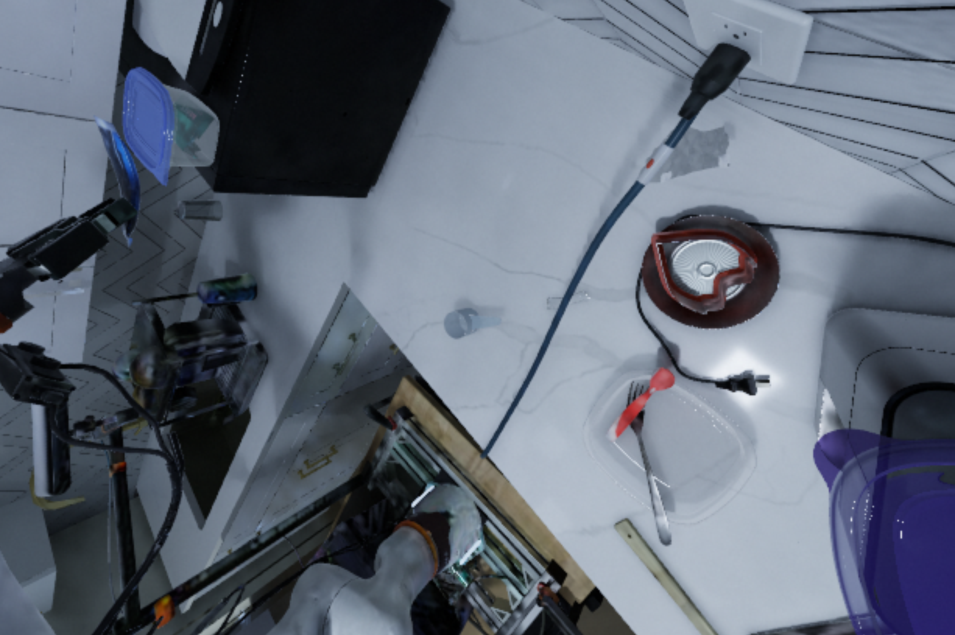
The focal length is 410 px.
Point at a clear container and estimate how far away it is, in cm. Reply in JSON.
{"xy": [198, 120], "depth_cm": 53.4}
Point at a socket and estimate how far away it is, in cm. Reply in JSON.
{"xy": [753, 30], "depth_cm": 24.8}
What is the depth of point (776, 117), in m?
0.44
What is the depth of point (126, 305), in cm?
135.6
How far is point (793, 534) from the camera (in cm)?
46.9
